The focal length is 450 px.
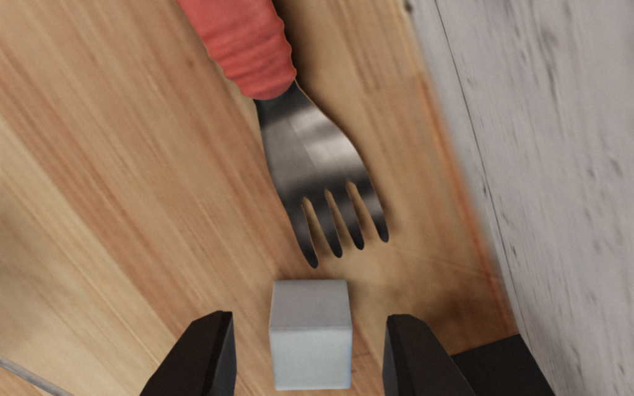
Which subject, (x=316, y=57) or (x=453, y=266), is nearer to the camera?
(x=316, y=57)

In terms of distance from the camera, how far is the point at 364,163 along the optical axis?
5.13 inches

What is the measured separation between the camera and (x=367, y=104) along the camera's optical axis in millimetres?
123

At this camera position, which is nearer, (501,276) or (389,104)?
(389,104)

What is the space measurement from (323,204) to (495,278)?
6.3cm

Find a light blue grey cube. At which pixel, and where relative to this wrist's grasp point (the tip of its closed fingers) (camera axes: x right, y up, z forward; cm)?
(303, 361), offset (-0.2, -0.3, -0.9)

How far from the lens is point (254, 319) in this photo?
155mm

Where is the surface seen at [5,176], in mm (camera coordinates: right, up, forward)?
(-90, 6, 131)

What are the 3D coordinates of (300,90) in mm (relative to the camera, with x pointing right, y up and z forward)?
(-4, 27, 115)

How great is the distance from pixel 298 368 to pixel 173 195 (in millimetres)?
63

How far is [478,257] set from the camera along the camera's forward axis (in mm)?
145

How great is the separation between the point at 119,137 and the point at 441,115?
89 millimetres

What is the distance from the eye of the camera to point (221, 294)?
0.494 ft

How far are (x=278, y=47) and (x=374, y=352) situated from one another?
0.112 m

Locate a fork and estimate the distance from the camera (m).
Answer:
[228, 32], 0.100 m

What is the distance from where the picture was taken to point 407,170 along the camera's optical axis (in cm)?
13.1

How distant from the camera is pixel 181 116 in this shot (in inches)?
4.87

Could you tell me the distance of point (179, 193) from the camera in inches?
5.27
